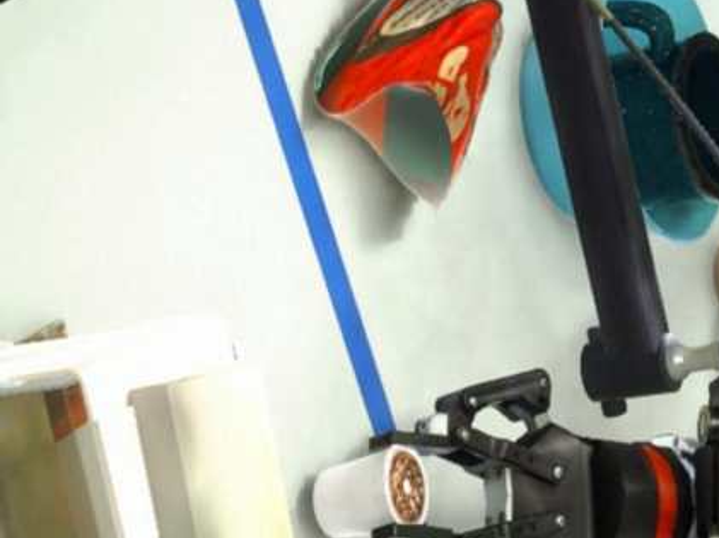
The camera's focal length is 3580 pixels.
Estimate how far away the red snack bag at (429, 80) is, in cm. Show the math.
Actual span ≈ 10.3 cm
Endpoints: (370, 144), (502, 4)
Span in pixels = √((502 - 370)² + (144 - 4)²) = 192 px
Distance = focal length · actual span / span in pixels = 3580 · 10.3 / 192 = 192.1 cm
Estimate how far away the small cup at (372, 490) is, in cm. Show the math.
Actual span ≈ 5.9 cm
Endpoints: (312, 502), (426, 480)
Span in pixels = √((426 - 312)² + (502 - 480)²) = 116 px
Distance = focal length · actual span / span in pixels = 3580 · 5.9 / 116 = 182.1 cm
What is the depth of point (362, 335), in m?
1.903
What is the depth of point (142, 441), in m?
1.440
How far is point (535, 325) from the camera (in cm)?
208.9
